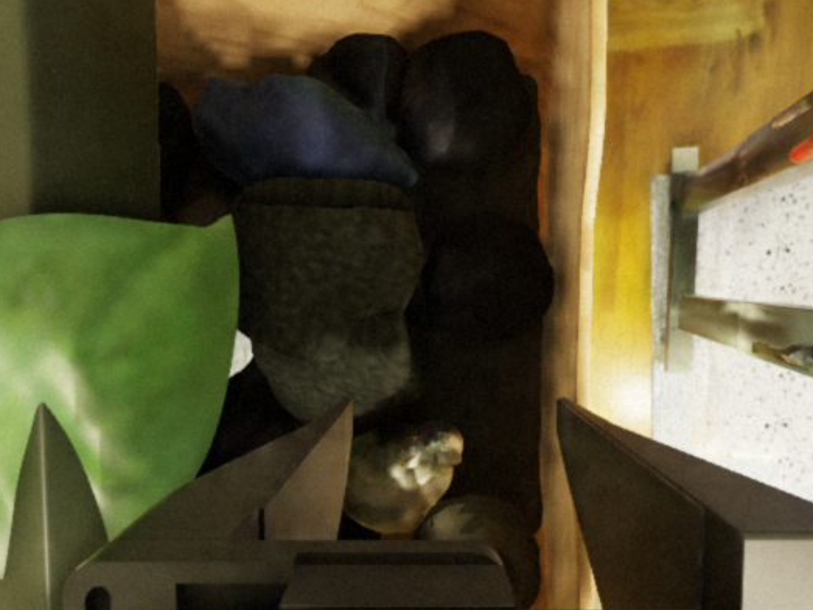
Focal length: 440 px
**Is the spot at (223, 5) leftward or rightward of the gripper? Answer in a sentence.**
In this image, the spot at (223, 5) sits on the gripper's left.

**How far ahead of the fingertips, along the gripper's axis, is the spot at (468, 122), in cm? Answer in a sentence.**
In the gripper's forward direction, the gap from the tips to the spot at (468, 122) measures 6.1 cm.

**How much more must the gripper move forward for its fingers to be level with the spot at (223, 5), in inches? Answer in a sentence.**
For the fingertips to be even with the spot at (223, 5), the arm must advance 2.9 in.

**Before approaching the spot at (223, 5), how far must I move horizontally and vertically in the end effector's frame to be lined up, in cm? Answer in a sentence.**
In the tool frame, pointing the fingers straight at the spot at (223, 5) calls for a shift of 10.5 cm left and 17.4 cm up.

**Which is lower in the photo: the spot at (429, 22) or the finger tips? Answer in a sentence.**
The finger tips are lower in the photo.

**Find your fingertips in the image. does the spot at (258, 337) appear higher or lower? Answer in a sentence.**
The spot at (258, 337) is higher in the image.

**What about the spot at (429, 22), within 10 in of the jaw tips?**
Yes

